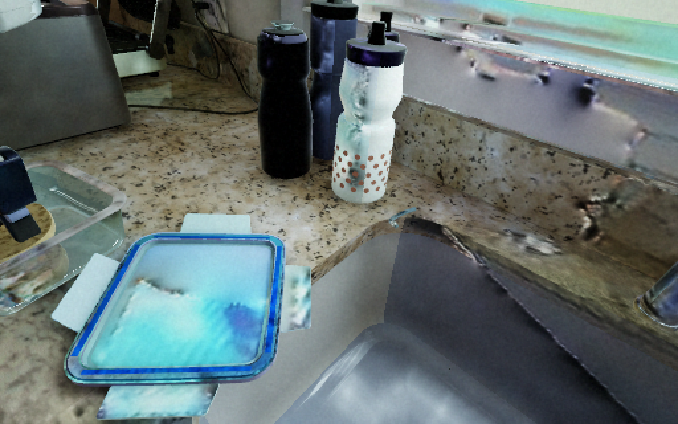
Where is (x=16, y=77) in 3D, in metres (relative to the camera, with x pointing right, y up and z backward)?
(-0.465, 0.194, -0.494)

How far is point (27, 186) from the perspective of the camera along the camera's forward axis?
0.283 meters

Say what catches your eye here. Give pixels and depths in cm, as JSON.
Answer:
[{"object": "black bottle", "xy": [290, 64], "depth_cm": 44.1}, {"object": "dotted white bottle", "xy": [366, 115], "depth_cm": 42.8}]

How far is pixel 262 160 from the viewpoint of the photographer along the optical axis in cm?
53.9

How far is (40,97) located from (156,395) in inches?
20.20

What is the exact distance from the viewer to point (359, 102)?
0.414 metres

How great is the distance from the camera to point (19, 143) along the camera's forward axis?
0.531 meters

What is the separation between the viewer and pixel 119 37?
2.647ft

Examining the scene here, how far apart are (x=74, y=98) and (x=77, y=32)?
101 millimetres

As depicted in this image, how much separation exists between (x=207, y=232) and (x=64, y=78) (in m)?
0.369

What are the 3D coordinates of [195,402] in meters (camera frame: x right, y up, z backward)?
(-0.113, -0.149, -0.269)

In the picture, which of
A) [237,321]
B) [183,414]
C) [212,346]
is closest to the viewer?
[183,414]

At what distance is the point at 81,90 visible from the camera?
0.557 meters

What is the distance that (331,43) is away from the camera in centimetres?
48.6

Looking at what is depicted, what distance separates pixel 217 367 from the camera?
29.1 cm

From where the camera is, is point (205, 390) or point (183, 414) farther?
point (205, 390)

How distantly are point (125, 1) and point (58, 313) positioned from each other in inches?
38.24

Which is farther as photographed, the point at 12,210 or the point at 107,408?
the point at 12,210
